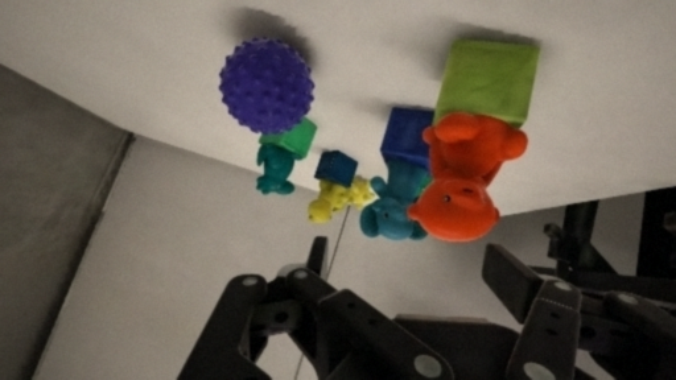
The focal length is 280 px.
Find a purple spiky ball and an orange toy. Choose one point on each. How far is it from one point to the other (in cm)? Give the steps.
Purple spiky ball: at (270, 104), depth ≈ 23.2 cm
Orange toy: at (453, 189), depth ≈ 17.6 cm
Difference in the image plane ≈ 14.8 cm
Depth difference = 23.2 − 17.6 = 5.6 cm
Distance = √(difference in the image plane² + depth difference²) = √(14.8² + 5.6²) = 15.8 cm
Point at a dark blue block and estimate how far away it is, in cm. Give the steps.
Pixel: (330, 169)
Edge pixels: (319, 162), (355, 174)
Span in pixels = √((355 − 319)² + (174 − 162)²) = 38 px
Actual span ≈ 7.1 cm
Depth = focal length × actual span ÷ span in pixels = 280 × 7.1 ÷ 38 = 52.3 cm
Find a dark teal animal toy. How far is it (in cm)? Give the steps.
Pixel: (273, 156)
Edge pixels: (269, 192), (282, 148)
Span in pixels = √((282 − 269)² + (192 − 148)²) = 46 px
Actual span ≈ 6.7 cm
Depth = focal length × actual span ÷ span in pixels = 280 × 6.7 ÷ 46 = 40.8 cm
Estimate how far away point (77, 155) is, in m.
0.928
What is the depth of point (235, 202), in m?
1.028
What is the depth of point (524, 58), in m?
0.179
